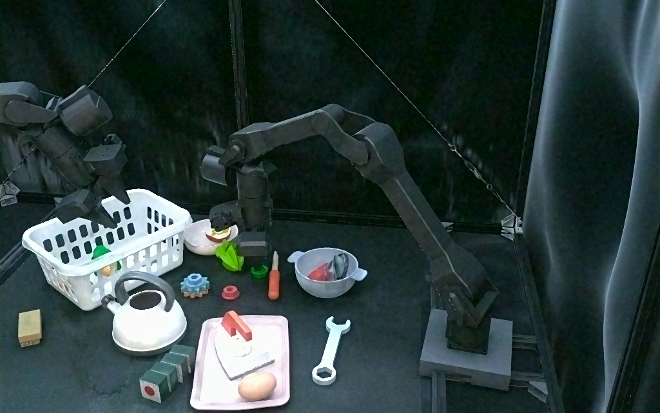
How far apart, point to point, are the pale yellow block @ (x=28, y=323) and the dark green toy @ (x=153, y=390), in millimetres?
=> 295
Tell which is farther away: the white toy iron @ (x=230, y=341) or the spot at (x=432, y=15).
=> spot at (x=432, y=15)
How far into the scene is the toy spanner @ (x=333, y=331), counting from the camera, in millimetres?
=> 1149
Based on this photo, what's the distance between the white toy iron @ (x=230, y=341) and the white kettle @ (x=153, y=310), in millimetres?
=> 140
